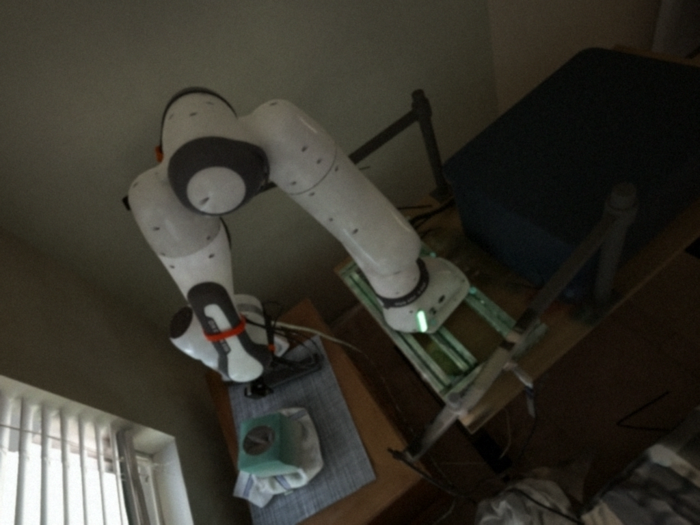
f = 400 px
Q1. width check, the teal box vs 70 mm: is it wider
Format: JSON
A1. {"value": true}

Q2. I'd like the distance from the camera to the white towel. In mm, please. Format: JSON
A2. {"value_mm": 1021}

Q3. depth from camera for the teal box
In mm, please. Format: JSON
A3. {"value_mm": 980}

